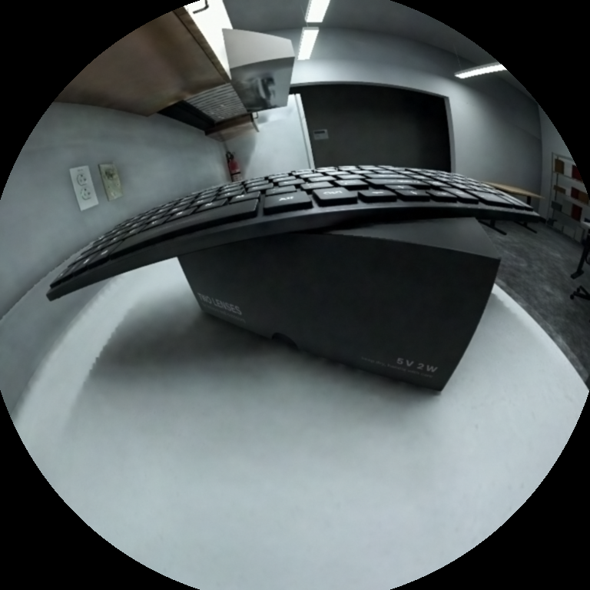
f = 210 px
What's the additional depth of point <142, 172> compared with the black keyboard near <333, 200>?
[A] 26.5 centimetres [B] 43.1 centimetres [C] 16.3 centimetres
B
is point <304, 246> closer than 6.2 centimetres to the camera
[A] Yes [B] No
B
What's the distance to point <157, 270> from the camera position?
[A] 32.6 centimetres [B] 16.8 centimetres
A
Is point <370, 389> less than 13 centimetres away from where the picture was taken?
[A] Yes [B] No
A
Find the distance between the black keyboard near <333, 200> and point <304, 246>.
2.2 centimetres
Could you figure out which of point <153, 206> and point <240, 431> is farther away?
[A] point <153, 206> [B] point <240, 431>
A
